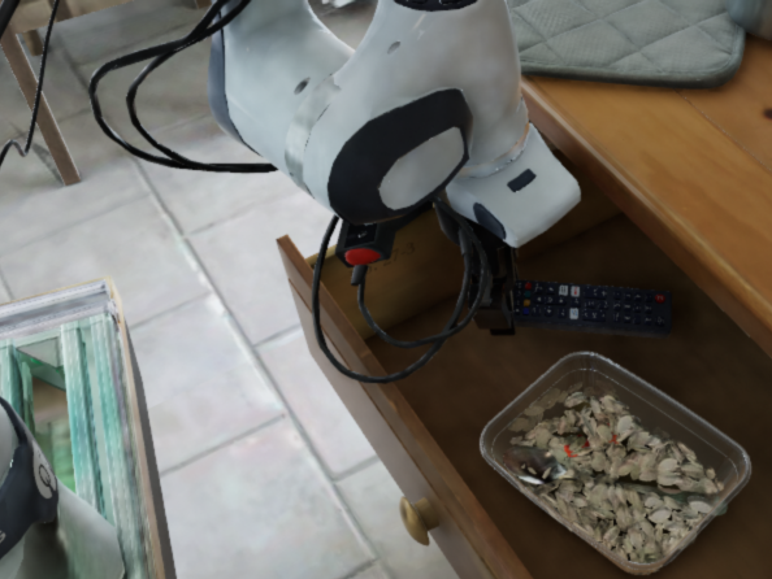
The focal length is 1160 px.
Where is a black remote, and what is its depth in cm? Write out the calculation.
Pixel: (646, 308)
Endpoints: (590, 332), (593, 285)
Apparent size = sqrt((593 - 590)**2 + (332 - 285)**2) = 47 px
True size ~ 4.3 cm
Distance = focal length * true size / apparent size = 1160 * 4.3 / 47 = 106.1 cm
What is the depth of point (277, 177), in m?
2.171
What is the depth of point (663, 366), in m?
1.031
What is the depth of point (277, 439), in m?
1.789
